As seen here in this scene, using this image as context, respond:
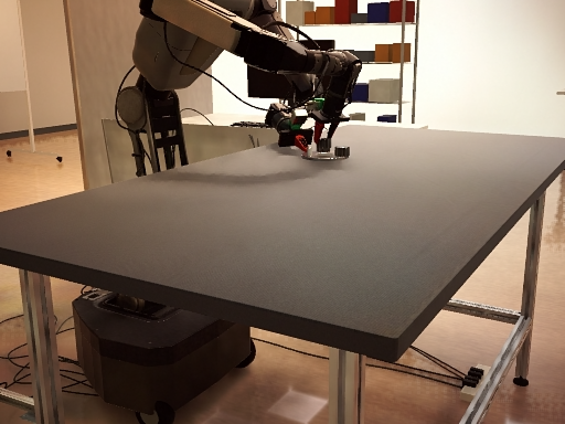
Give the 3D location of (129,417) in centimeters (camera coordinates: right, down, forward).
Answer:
(-51.6, 69.4, 217.5)

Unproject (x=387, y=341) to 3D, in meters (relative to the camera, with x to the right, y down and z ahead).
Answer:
(0.119, 0.146, 0.727)

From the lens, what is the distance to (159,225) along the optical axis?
3.869 feet

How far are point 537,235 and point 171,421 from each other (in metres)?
1.37

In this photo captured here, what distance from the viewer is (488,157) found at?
1859mm

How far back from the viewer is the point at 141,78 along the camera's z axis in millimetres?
2045

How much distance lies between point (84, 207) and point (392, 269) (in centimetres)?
68.8

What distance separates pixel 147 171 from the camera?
3621mm

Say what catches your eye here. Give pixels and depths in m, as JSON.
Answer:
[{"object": "silver carrier plate", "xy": [322, 156], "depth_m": 1.849}]

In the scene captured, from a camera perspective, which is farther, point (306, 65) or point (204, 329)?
point (204, 329)

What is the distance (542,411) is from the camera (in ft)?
7.21

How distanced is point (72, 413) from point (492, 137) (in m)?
1.74

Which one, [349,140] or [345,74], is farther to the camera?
[349,140]

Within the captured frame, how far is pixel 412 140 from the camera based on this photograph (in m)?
2.19

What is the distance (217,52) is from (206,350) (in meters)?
0.98

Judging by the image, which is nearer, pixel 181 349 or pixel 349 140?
pixel 181 349

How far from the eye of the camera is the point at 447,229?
1.15m

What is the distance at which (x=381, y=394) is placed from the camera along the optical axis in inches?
90.84
